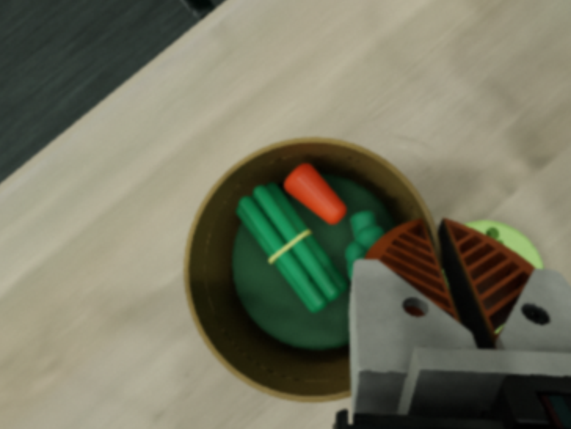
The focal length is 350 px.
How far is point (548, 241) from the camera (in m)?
0.301
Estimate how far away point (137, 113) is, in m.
0.332
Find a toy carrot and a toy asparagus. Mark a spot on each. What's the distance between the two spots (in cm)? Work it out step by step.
Toy carrot: pixel (330, 208), depth: about 20.5 cm
Toy asparagus: pixel (328, 283), depth: about 19.7 cm
Offset in the image plane: about 4.2 cm
Depth offset = 20.5 - 19.7 = 0.8 cm
Straight-line distance = sqrt(offset in the image plane^2 + depth offset^2) = sqrt(4.2^2 + 0.8^2) = 4.3 cm
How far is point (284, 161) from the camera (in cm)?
21.5
